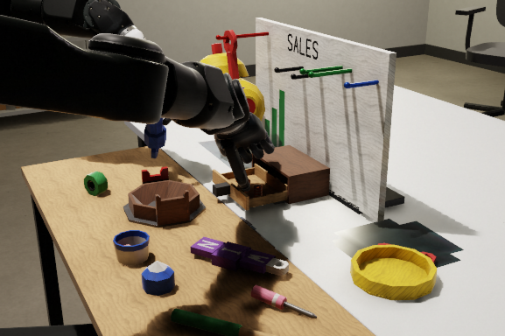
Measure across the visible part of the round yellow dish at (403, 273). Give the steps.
True span: about 10.4 cm
Opposite edges: (351, 264), (435, 280)
Span in pixels = sqrt((435 - 351)^2 + (280 - 264)^2) = 86 px
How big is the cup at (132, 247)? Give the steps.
True span: about 4.5 cm
Opposite edges: (114, 247), (148, 247)
Span in pixels = 148 - 114 = 34 px
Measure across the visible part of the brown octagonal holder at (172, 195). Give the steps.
True span: about 10.9 cm
Opposite edges: (128, 201), (197, 192)
Span in pixels = sqrt((197 - 128)^2 + (201 - 192)^2) = 70 px
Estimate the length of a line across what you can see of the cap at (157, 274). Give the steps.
True span: about 4.3 cm
Opposite edges: (156, 260), (159, 295)
Span in pixels = sqrt((159 - 156)^2 + (295 - 260)^2) = 35 px
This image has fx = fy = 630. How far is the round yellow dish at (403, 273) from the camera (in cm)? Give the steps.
Depth = focal length * true span / span in pixels = 630 * 10.4 / 86 = 76.2 cm
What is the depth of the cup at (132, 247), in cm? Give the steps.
Depth = focal length * true span / span in pixels = 630 * 4.5 / 34 = 83.4 cm
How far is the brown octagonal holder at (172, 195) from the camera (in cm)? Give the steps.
Depth = focal length * true span / span in pixels = 630 * 10.9 / 70 = 98.1 cm
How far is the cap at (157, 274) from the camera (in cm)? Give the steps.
Depth = focal length * true span / span in pixels = 630 * 4.3 / 35 = 77.4 cm
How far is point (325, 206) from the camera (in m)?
1.022
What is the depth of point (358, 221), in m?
0.970
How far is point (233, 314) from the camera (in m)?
0.743
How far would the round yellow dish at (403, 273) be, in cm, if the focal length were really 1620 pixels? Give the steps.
Depth = focal length * true span / span in pixels = 1620 * 10.4 / 86 = 195.9 cm
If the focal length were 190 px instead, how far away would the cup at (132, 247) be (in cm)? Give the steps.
Depth = focal length * true span / span in pixels = 190 * 4.5 / 34 = 25.1 cm
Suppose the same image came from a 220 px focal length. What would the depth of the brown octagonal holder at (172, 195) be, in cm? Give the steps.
Depth = focal length * true span / span in pixels = 220 * 10.9 / 70 = 34.3 cm
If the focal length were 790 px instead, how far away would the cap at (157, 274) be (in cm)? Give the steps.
Depth = focal length * true span / span in pixels = 790 * 4.3 / 35 = 97.1 cm
